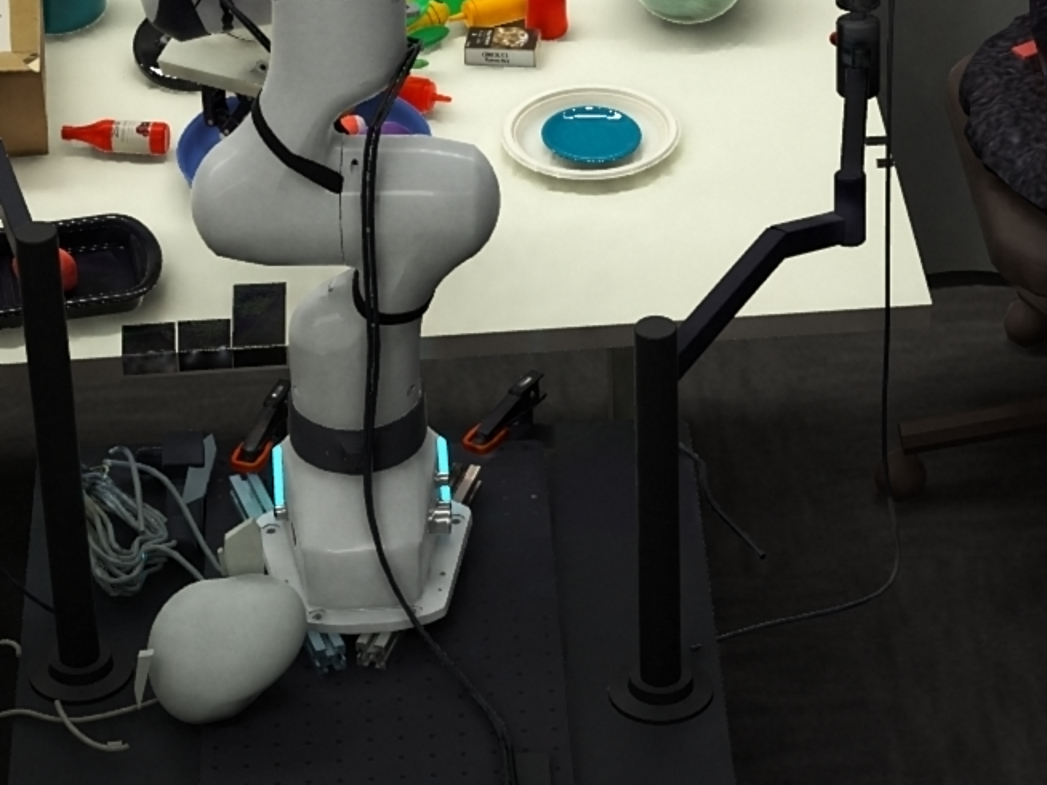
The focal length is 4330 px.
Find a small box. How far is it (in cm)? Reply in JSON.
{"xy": [522, 50], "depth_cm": 442.8}
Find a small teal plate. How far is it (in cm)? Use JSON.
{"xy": [609, 135], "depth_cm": 430.9}
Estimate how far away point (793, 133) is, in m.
4.319
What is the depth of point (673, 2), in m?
4.466
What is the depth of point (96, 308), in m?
4.049
